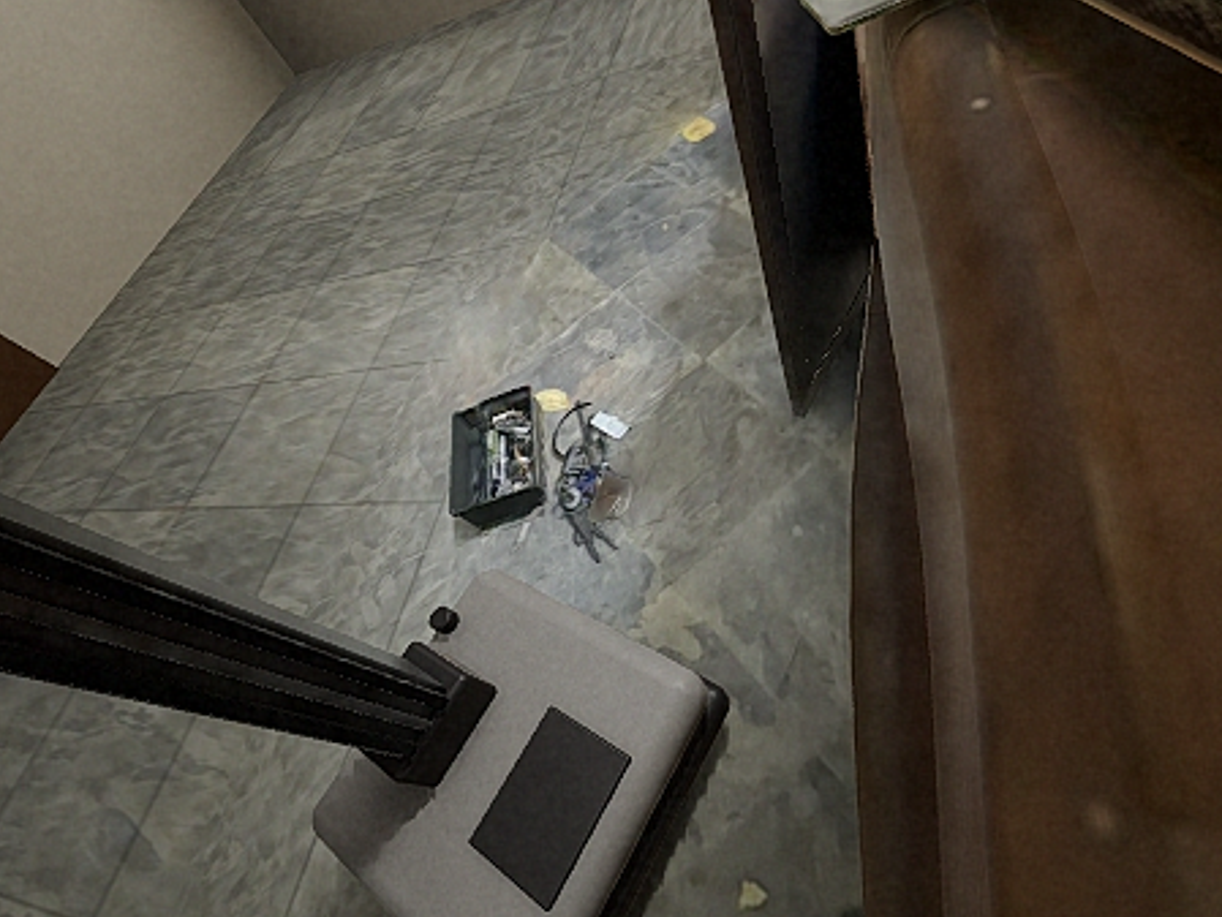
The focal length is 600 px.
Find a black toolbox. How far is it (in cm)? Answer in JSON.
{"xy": [464, 496], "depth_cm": 134.3}
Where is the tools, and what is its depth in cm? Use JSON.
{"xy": [499, 474], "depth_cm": 133.9}
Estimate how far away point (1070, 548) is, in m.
0.095
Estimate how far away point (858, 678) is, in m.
0.189
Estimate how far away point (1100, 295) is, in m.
0.119
